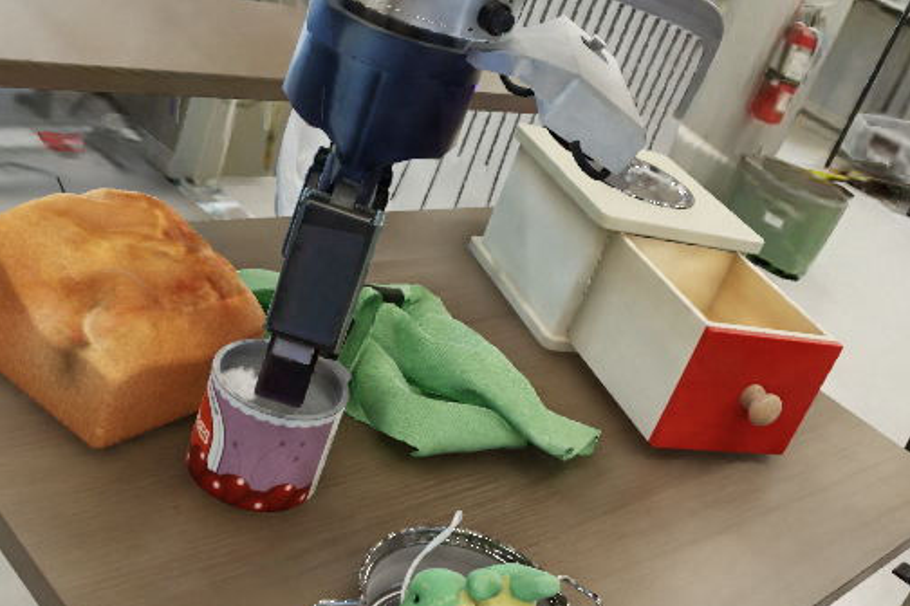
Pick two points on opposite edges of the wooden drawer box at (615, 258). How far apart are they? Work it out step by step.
True size ~ 28.5 cm
Edge pixels: (512, 164), (797, 425)
Size in the image = sqrt((797 - 512)**2 + (425 - 164)**2) = 386 px
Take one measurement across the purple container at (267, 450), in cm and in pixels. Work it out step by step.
True size ~ 6.3 cm
Edge pixels: (193, 428), (322, 467)
Size in the image = sqrt((322 - 193)**2 + (467 - 428)**2) = 135 px
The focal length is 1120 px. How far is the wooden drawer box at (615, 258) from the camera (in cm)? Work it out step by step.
Depth = focal length * true size / size in the image = 1120 * 28.5 / 386 = 82.7 cm
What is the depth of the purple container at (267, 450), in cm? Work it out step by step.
Depth = focal length * true size / size in the image = 1120 * 6.3 / 135 = 52.3 cm
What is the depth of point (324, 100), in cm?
43.8
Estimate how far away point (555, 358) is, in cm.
77.6
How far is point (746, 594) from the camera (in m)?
0.61
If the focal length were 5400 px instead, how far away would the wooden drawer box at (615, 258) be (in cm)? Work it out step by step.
Depth = focal length * true size / size in the image = 5400 * 28.5 / 386 = 398.7 cm
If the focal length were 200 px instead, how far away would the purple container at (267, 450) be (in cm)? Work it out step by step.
Depth = focal length * true size / size in the image = 200 * 6.3 / 135 = 9.3 cm
